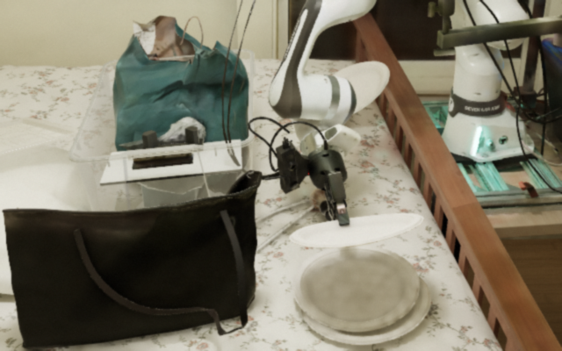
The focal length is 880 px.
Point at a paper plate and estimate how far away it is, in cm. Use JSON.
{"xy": [392, 226], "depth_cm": 166.2}
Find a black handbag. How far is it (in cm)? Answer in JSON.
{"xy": [49, 254], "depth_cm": 155.3}
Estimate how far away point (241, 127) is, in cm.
211.2
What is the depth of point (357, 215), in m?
2.017
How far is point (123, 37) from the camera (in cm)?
288.5
